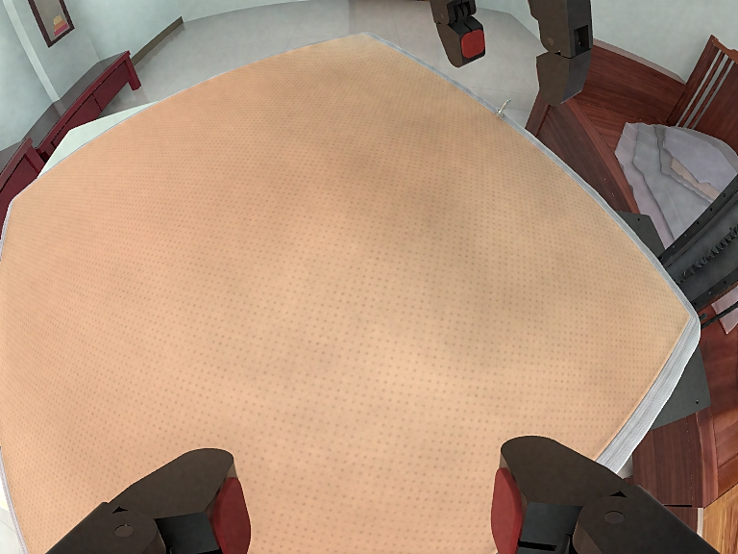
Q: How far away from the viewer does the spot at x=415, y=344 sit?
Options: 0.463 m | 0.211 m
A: 0.211 m
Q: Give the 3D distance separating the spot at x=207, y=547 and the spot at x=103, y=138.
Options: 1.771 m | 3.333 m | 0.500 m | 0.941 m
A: 0.500 m
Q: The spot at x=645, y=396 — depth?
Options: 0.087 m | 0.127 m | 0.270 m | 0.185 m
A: 0.185 m
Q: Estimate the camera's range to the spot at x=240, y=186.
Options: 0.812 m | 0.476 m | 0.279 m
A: 0.279 m
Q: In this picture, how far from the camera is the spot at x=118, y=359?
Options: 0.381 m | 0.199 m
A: 0.199 m
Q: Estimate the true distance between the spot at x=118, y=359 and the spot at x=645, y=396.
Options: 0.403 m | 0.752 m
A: 0.403 m
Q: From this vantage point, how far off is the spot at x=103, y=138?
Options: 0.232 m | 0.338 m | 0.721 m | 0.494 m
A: 0.338 m
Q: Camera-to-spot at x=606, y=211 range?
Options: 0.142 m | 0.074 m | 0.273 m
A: 0.273 m
